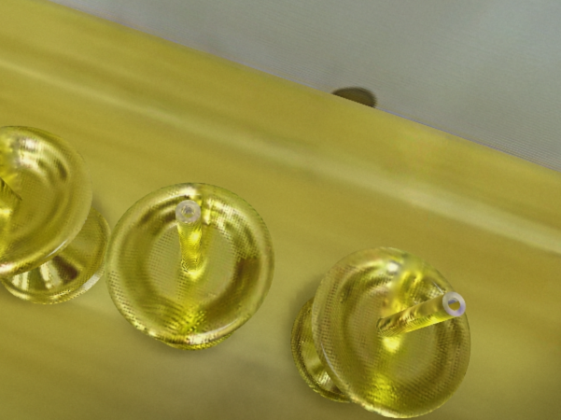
Q1. What distance separates the gold candle holder at (184, 253) from the spot at (453, 338) (m)? Just the number.
A1. 0.124

Q2. i need the depth for the gold candle holder at (184, 253)
Answer in m. Just the number.
A2. 0.172

Q3. The spot at (77, 187) is how far from the camera (m)? Just the number.
A3. 0.192

Q4. Quick sanity check: the spot at (176, 278) more than 0.32m out from the camera? (Y/N)
A4. N

Q5. How far from the camera would you say the spot at (360, 281) is (m)? Just the number.
A5. 0.203

Q6. How far into the scene is the spot at (337, 301), counting from the camera (m)? Just the number.
A6. 0.195

